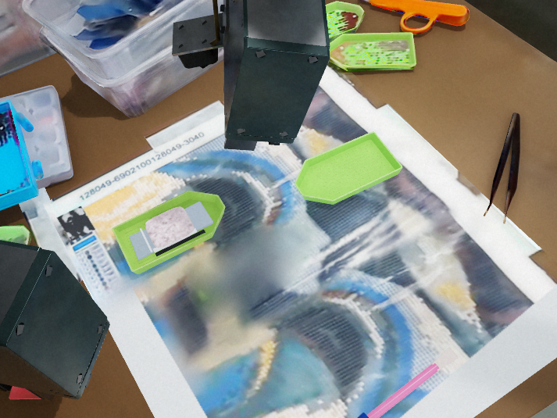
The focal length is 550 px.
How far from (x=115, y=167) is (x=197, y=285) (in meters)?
0.148

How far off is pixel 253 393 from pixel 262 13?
25.5 cm

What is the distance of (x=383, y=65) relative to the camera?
0.549m

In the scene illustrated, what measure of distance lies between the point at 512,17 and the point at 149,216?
729 millimetres

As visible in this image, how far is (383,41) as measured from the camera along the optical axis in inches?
22.66

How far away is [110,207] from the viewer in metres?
0.486

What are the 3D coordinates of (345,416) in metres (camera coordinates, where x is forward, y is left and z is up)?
(0.379, -0.046, -0.142)

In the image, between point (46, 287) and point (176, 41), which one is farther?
point (176, 41)

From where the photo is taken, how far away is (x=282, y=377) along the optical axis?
39.6cm

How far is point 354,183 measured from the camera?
0.481 metres

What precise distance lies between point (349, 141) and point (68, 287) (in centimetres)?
31.7

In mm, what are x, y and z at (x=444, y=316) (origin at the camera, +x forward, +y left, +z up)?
(413, -125, -81)

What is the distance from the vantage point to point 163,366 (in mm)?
406

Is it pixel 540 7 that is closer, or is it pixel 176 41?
pixel 176 41

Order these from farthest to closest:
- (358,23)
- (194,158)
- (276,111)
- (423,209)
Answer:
(358,23), (194,158), (423,209), (276,111)

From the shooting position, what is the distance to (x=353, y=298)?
425mm

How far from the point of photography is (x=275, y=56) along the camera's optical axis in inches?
10.79
